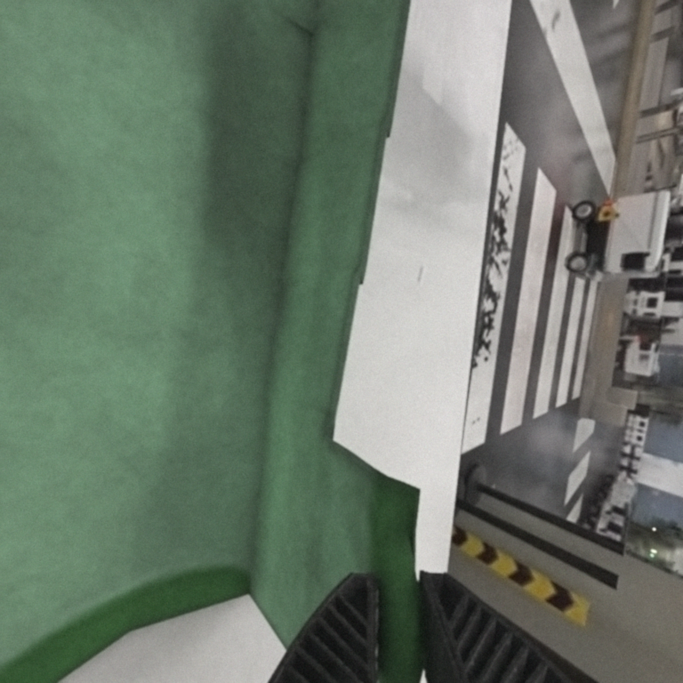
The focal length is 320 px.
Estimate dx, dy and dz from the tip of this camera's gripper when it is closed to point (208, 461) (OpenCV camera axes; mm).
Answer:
(-95, -9, 92)

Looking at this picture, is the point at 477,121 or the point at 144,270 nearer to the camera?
the point at 144,270

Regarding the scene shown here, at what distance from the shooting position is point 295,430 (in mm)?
172

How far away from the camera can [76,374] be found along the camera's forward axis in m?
0.141

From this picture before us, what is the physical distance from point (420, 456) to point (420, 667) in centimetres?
29.5

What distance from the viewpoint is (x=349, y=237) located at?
0.530 ft

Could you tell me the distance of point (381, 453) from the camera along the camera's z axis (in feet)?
1.027

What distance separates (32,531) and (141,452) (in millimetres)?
48

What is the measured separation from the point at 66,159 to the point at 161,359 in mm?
93

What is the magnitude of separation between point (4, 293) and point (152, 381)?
65mm

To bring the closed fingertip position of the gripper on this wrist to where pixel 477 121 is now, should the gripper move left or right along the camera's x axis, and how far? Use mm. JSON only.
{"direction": "right", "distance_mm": 140}

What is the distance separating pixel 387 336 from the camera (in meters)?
0.297

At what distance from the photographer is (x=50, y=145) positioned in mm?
126

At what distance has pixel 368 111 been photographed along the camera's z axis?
0.526 feet

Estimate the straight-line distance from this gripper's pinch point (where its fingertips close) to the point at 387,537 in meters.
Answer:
0.019

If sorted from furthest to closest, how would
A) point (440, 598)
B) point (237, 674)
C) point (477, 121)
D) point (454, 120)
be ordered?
point (477, 121), point (454, 120), point (237, 674), point (440, 598)

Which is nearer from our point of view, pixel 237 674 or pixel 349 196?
pixel 349 196

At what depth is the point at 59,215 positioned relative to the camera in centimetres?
13.1

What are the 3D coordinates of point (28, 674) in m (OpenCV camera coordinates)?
(-0.141, 0.150, 0.142)

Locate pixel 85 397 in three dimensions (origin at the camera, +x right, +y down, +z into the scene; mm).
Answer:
(-117, 25, 144)

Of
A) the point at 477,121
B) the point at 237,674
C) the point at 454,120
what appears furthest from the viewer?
the point at 477,121

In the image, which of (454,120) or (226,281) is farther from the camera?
(454,120)

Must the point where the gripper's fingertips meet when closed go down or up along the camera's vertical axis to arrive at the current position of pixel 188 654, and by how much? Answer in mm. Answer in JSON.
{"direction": "down", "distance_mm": 117}

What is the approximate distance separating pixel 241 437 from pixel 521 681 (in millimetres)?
164

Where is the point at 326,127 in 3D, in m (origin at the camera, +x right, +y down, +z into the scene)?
(-0.009, -0.124, 0.184)

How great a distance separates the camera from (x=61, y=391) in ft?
0.452

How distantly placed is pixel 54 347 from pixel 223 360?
0.243 feet
